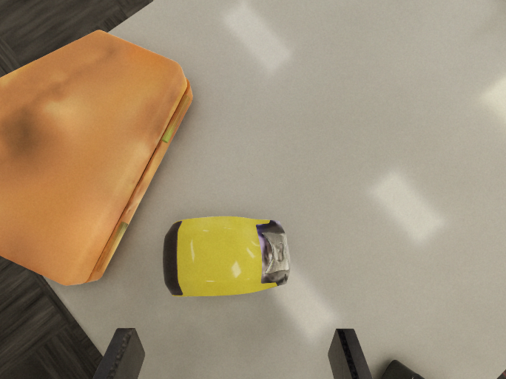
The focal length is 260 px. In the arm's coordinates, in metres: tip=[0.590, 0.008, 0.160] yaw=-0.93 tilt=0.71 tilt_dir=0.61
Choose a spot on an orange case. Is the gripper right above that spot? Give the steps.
Orange case: at (12, 159)
Where the gripper would land: (238, 290)
Error right in the picture ≈ -0.165 m
Error up in the picture ≈ 0.098 m
Picture right, in the arm's axes = (cos(yaw), sin(yaw)) = (cos(-0.93), sin(-0.93)) = (0.598, -0.802)
Picture up, in the arm's axes = (-sin(yaw), cos(yaw)) = (0.802, 0.598)
Move = error right × picture right + error up × picture up = -0.165 × (0.598, -0.802) + 0.098 × (0.802, 0.598) = (-0.020, 0.191) m
New position = tip + move = (0.590, 0.008) + (-0.020, 0.191) = (0.570, 0.199) m
Distance to move = √((-0.020)² + 0.191²) = 0.192 m
Lined up (within 0.02 m)? 0.192 ≥ 0.02, so no
